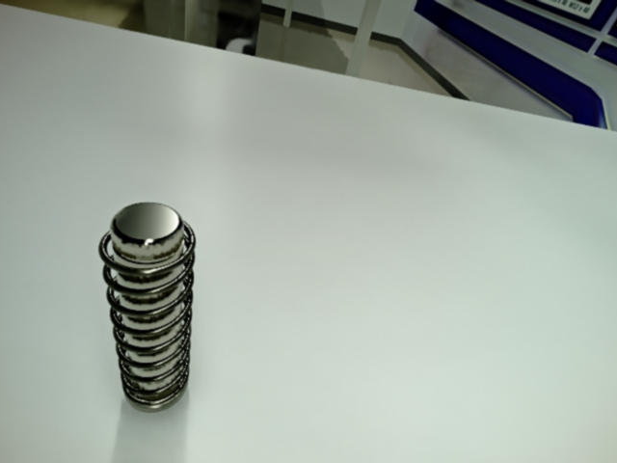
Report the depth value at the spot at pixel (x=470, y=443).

10.9 cm

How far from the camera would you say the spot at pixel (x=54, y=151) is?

16.9 cm

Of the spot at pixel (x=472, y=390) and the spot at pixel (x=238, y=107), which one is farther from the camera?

the spot at pixel (x=238, y=107)

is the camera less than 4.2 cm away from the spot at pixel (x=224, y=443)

no

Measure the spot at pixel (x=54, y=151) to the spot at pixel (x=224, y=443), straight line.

14.5 cm

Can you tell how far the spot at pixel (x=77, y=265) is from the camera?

12.7 cm

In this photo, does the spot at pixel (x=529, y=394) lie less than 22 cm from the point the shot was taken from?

yes

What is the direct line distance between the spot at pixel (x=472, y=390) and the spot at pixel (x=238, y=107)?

20.8 cm

